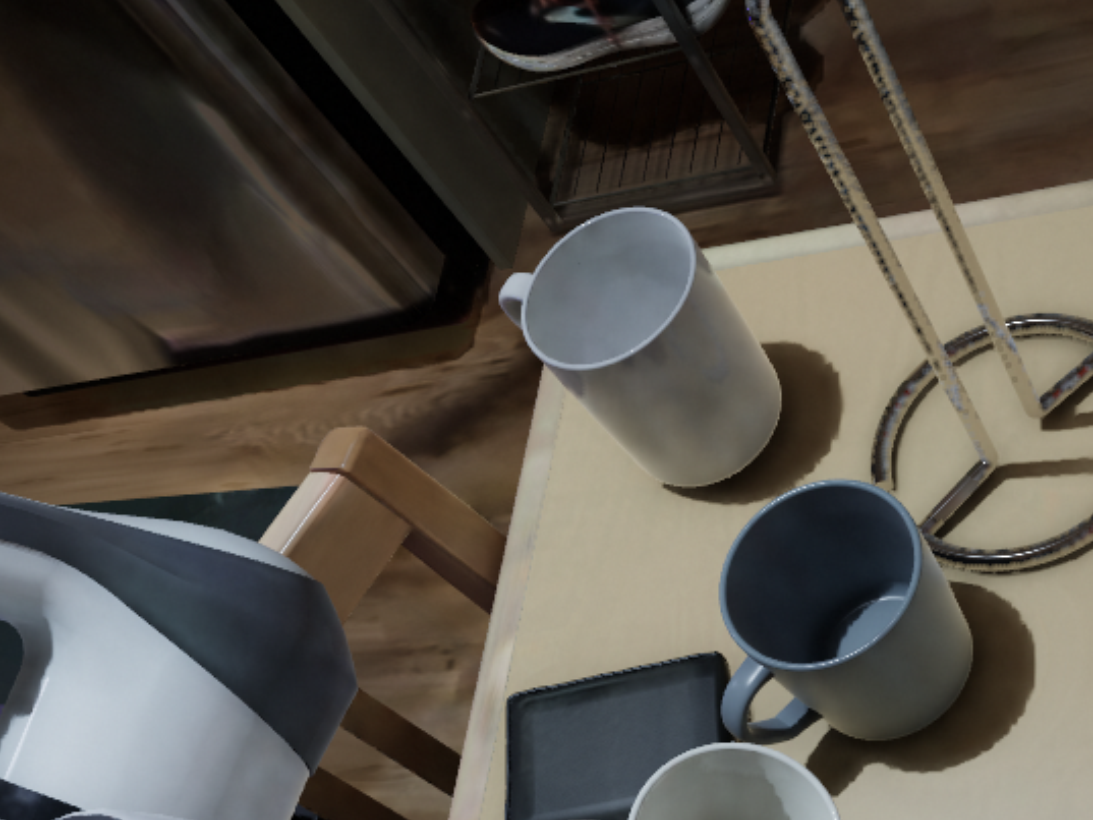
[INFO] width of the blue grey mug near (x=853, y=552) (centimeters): 10
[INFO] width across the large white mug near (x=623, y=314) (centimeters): 8
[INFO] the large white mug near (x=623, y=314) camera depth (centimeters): 88
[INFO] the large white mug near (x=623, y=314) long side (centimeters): 14
